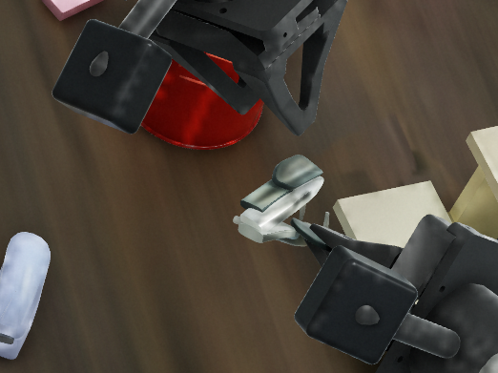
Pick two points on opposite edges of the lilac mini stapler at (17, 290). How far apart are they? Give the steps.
Actual span ≈ 7.6 cm
Endpoints: (0, 356), (33, 233)
Span in the image = √((33 − 0)² + (356 − 233)²) = 127 px
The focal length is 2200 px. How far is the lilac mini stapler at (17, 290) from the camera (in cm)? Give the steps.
Depth = focal length × actual span / span in the image = 2200 × 7.6 / 127 = 131.7 cm
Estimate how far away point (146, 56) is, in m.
1.003
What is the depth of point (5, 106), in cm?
142.5
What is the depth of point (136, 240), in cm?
139.4
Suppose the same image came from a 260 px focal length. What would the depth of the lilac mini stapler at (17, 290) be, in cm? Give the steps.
Depth = focal length × actual span / span in the image = 260 × 7.6 / 127 = 15.6 cm
